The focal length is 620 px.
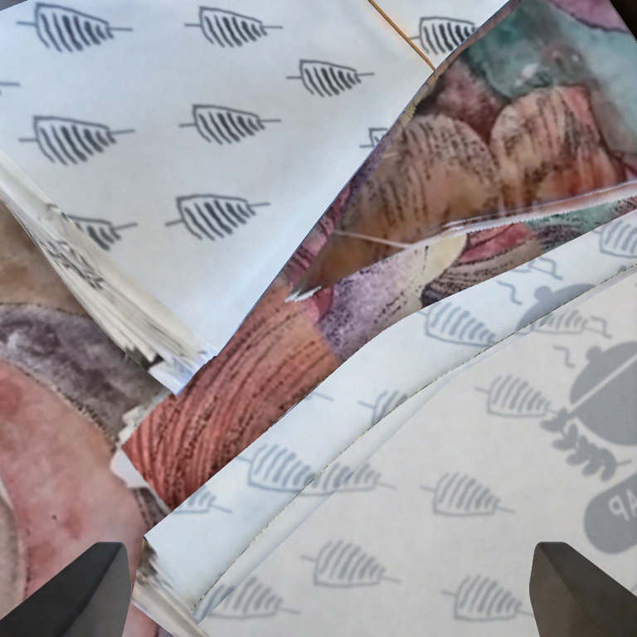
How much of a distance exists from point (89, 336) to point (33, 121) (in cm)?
6.9

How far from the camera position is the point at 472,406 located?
209 millimetres

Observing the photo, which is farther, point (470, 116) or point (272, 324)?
point (470, 116)

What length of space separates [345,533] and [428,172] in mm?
133

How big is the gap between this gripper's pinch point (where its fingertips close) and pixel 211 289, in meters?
0.107

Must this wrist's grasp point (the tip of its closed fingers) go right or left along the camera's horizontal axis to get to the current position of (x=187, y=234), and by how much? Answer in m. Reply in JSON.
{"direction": "left", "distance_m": 0.041}

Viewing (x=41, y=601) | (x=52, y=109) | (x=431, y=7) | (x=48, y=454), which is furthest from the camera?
(x=431, y=7)

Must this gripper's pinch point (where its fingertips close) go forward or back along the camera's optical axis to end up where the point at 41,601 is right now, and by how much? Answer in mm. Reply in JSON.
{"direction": "back", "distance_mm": 18}

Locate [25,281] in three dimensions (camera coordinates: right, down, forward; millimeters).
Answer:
(-97, -12, 207)

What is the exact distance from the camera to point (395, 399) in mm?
209

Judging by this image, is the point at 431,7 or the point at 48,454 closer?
the point at 48,454

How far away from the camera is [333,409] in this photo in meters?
0.205

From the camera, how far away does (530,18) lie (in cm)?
25.3

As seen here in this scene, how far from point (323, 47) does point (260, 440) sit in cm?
13.5

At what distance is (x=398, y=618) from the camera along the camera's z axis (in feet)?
0.646

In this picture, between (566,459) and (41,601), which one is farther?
(566,459)

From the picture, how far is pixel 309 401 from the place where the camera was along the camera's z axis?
0.204 metres

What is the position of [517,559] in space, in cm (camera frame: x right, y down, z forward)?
(6.6, 7.9, 20.5)

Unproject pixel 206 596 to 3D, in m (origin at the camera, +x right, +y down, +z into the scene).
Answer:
(-0.035, 0.086, 0.191)

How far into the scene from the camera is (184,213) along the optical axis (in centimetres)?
18.5

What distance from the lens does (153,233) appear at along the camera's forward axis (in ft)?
0.596

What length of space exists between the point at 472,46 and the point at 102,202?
159mm

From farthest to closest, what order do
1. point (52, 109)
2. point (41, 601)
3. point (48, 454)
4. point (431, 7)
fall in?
1. point (431, 7)
2. point (48, 454)
3. point (52, 109)
4. point (41, 601)

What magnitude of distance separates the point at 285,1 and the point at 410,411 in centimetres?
14.6

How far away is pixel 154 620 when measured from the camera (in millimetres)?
200

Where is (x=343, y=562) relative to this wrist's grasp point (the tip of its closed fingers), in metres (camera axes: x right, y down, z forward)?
(0.006, 0.039, 0.103)

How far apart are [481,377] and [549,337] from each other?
0.029 meters
